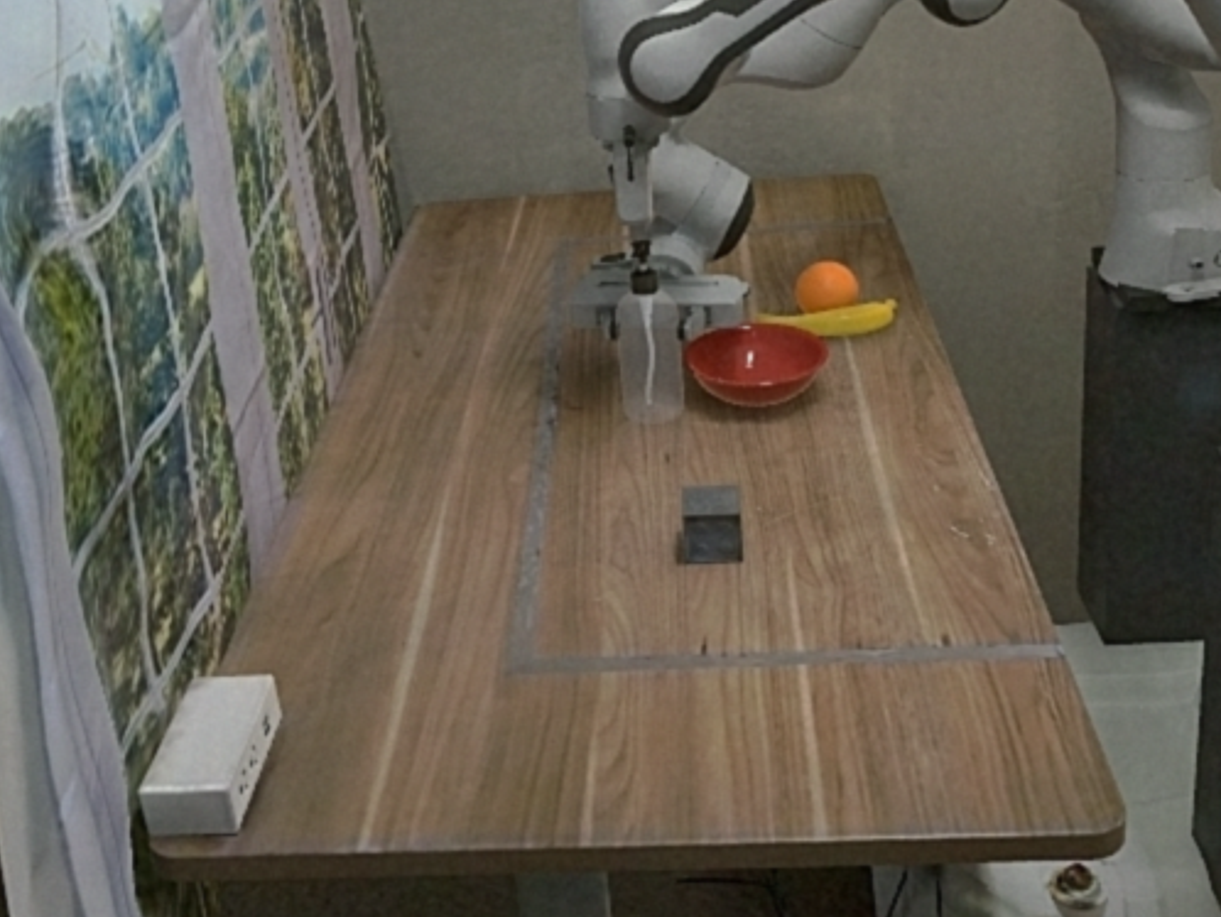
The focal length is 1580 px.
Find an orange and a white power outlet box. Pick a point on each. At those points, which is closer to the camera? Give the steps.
Orange: at (829, 283), depth: about 195.1 cm
White power outlet box: at (219, 763), depth: about 121.4 cm
Depths: 121.4 < 195.1
Closer: white power outlet box
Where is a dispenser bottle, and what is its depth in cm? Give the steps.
Position in the image: (643, 317)
Edge pixels: (641, 240), (654, 423)
Size in the image = sqrt((654 - 641)^2 + (423 - 240)^2) = 183 px
Real size: about 21.1 cm
Distance from the camera = focal length * real size / size in the image = 1580 * 21.1 / 183 = 182.2 cm
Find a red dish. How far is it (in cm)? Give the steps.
Position in the image: (746, 354)
Edge pixels: (684, 365), (823, 365)
Size in the image = 823 - 684 = 139 px
Real size: about 15.5 cm
Distance from the camera = focal length * real size / size in the image = 1580 * 15.5 / 139 = 176.2 cm
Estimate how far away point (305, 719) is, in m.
1.33
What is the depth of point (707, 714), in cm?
128.9
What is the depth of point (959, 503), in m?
1.56
